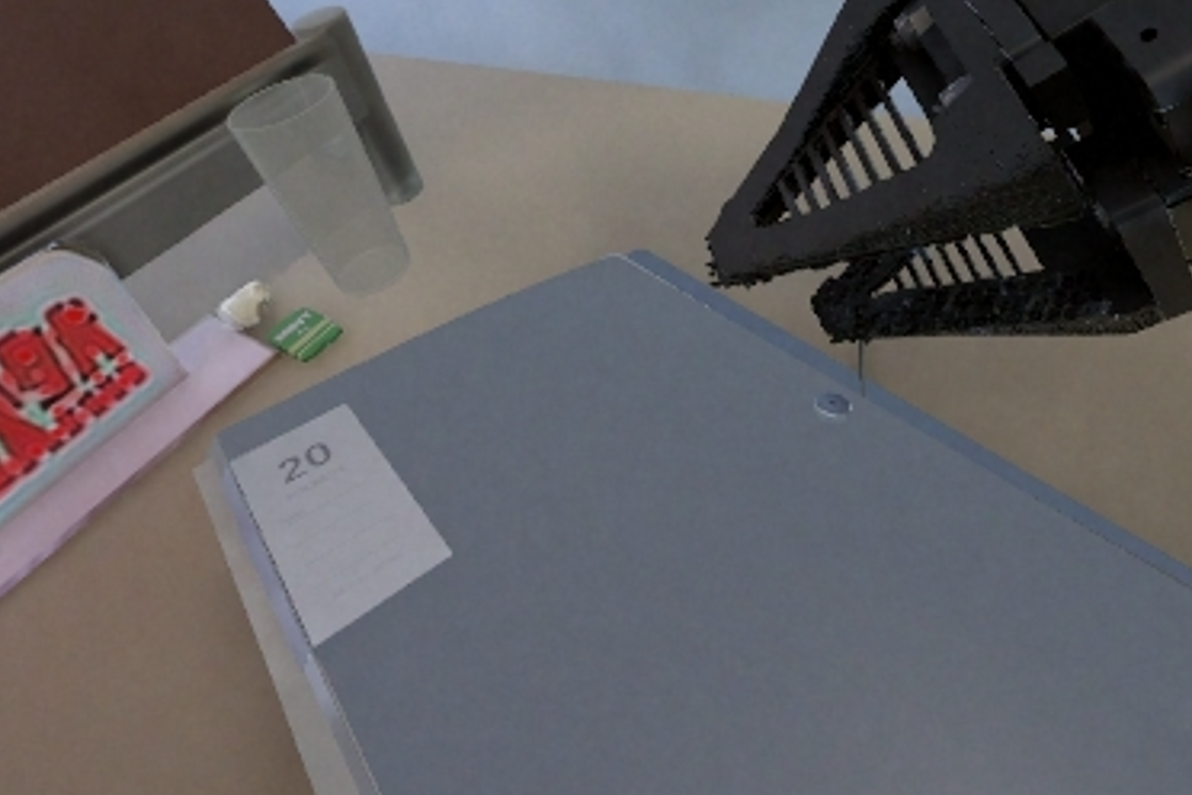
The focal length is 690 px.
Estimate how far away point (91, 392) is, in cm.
38.3
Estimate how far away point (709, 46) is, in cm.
177.9
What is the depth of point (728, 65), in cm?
178.3
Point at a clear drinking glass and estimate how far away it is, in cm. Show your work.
Location: (370, 245)
Opposite edges: (272, 86), (374, 291)
Size in the image = √((374 − 272)² + (291 − 86)²) = 229 px
Physical size ≈ 13.6 cm
Distance = focal length × physical size ÷ size in the image = 690 × 13.6 ÷ 229 = 41.0 cm
